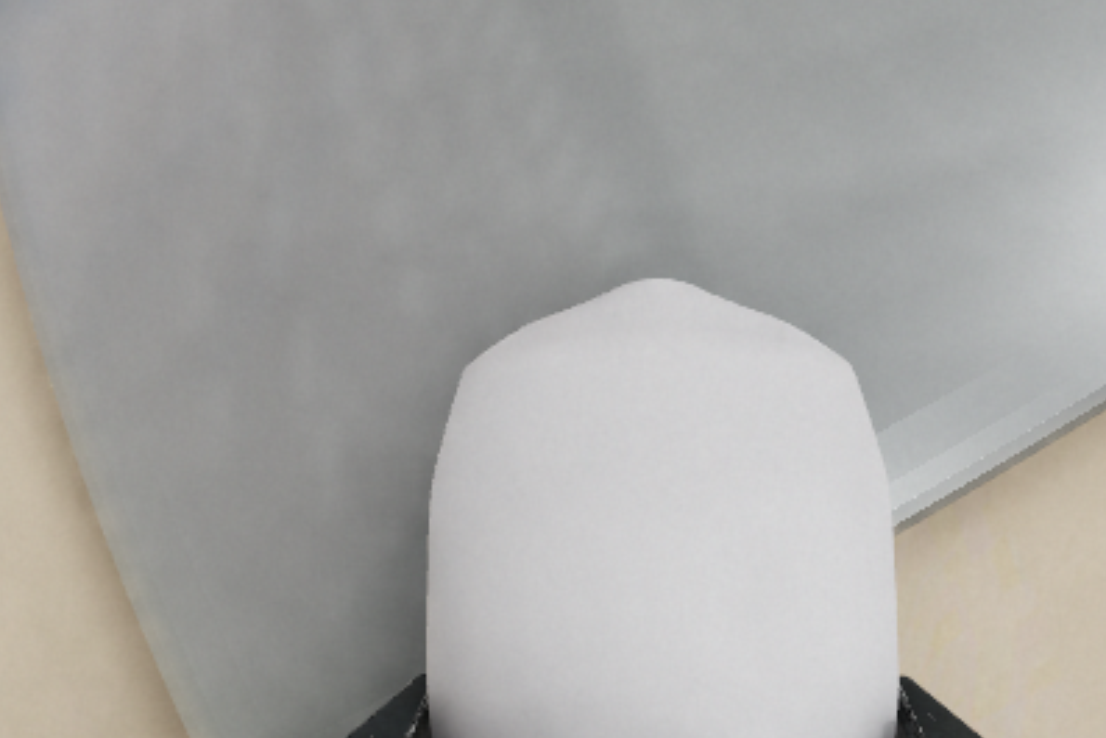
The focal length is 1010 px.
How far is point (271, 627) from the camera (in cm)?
17.1
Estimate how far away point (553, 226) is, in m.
0.185
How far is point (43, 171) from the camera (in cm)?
18.7
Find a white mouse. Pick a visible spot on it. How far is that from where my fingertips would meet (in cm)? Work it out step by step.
Where the fingertips would meet: pixel (663, 687), depth: about 13.5 cm
White mouse: pixel (675, 572), depth: about 11.8 cm
Ahead = object depth - fingertip depth = 11.8 - 13.5 = -1.7 cm
Right of the fingertips: about 0.1 cm
Down from the fingertips: about -1.8 cm
Distance = sqrt(ahead^2 + right^2 + down^2) = sqrt((-1.7)^2 + 0.1^2 + (-1.8)^2) = 2.5 cm
